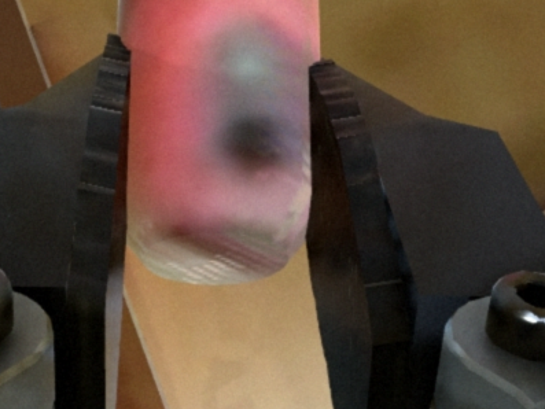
[INFO] range delta pixel (321, 205) minus pixel (518, 375): 0.039 m
[INFO] range delta pixel (269, 126) minus pixel (69, 313): 0.037 m
[INFO] range delta pixel (250, 272) minus pixel (371, 158): 0.028 m
[INFO] real distance the red screwdriver at pixel (213, 61) to pixel (69, 313): 0.044 m
[INFO] est. distance pixel (518, 375) to pixel (321, 205): 0.041 m
[INFO] the red screwdriver at pixel (213, 61) observed depth: 0.115 m
[INFO] range pixel (508, 276) to pixel (269, 126): 0.045 m
[INFO] pixel (508, 276) observed depth: 0.072 m
